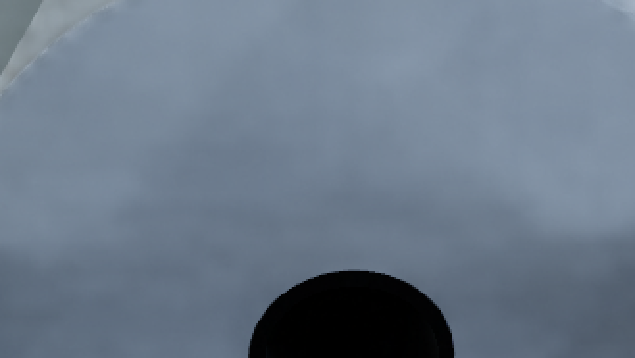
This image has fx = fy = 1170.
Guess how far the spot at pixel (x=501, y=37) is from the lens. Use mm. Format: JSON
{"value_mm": 83}
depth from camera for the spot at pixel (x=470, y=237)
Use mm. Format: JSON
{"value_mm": 90}
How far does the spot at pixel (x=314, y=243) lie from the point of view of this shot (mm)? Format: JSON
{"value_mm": 90}
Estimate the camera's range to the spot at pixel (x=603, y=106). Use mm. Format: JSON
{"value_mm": 86}
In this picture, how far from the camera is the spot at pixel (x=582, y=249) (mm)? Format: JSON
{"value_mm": 91}
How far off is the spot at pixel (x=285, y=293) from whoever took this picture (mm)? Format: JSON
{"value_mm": 92}
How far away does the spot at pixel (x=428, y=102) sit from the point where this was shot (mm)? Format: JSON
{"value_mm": 85}
